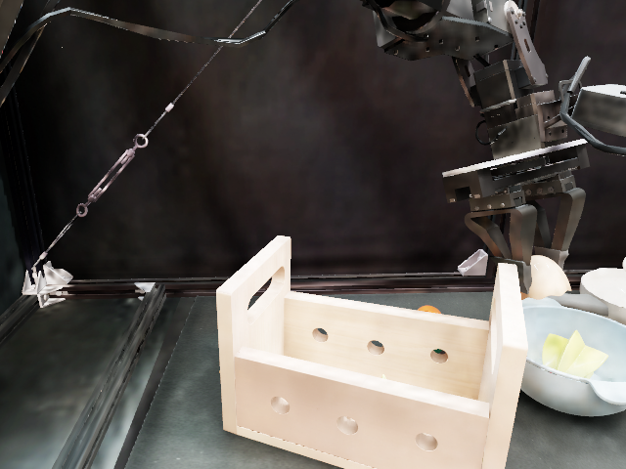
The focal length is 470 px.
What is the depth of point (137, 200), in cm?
60.6
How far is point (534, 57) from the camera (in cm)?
39.8
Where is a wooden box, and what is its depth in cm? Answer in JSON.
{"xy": [347, 400], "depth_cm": 33.2}
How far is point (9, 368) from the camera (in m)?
0.496
